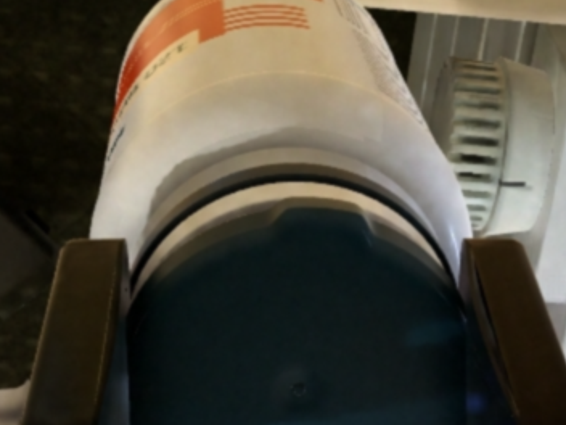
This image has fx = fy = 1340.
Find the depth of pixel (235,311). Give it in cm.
13.9 cm
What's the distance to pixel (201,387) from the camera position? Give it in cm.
14.3 cm
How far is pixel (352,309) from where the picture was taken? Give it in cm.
13.9 cm
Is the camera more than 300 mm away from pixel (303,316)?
No
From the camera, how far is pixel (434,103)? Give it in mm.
476 mm
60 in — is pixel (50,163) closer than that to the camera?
Yes
